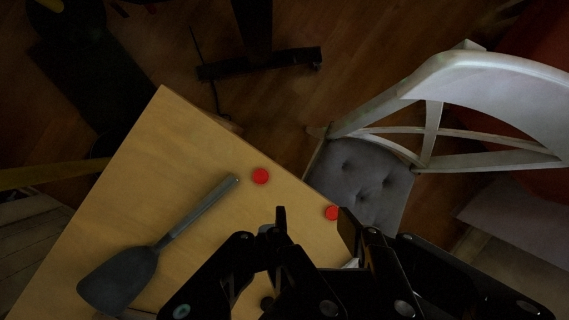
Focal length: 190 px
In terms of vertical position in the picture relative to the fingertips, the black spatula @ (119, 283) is further down.
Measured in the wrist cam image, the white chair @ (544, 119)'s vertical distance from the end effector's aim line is 0.086 m up.
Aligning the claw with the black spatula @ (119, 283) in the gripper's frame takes 0.319 m to the left and 0.211 m down.
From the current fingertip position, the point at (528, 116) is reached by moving 0.370 m to the right, 0.090 m up and 0.144 m forward.
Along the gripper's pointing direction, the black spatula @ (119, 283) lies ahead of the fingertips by 0.172 m.
